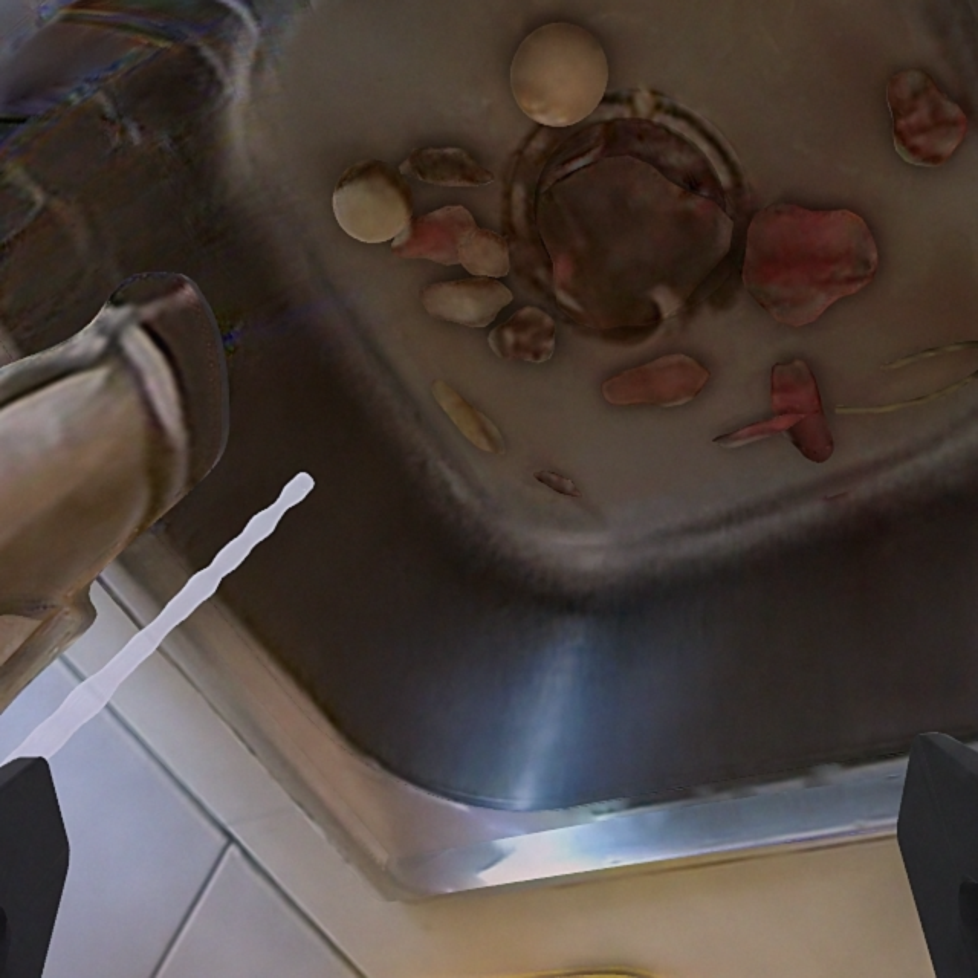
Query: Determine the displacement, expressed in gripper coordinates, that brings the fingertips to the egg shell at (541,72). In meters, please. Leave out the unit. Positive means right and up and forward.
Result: [0.027, 0.033, 0.395]
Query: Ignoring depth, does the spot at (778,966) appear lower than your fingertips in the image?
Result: yes
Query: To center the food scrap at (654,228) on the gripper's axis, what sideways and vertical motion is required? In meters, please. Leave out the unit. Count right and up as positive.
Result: [0.081, -0.036]
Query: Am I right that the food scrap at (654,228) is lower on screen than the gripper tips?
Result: no
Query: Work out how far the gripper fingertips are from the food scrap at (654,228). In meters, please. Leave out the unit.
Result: 0.425
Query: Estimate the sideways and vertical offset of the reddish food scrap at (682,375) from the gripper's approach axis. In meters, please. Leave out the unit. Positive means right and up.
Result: [0.100, -0.109]
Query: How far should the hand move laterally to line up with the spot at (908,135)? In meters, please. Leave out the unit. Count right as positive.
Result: 0.175
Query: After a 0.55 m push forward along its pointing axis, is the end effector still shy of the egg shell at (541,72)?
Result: no
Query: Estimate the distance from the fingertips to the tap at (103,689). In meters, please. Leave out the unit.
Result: 0.134
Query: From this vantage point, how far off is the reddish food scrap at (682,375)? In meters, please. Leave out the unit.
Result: 0.541
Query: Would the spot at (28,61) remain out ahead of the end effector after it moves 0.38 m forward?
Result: no
